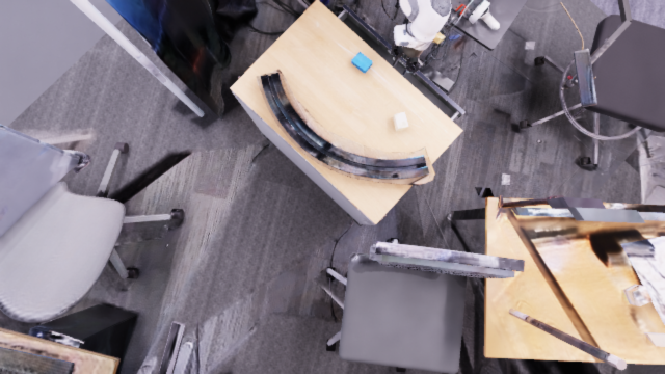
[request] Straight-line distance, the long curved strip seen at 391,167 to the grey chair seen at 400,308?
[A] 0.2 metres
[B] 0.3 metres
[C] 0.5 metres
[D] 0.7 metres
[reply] [D]
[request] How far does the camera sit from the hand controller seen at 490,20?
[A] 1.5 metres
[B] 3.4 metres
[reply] [A]
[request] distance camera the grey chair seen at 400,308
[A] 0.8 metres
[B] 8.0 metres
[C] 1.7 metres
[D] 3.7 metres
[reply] [C]
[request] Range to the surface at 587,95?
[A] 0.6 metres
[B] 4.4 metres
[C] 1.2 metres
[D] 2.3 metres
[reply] [C]
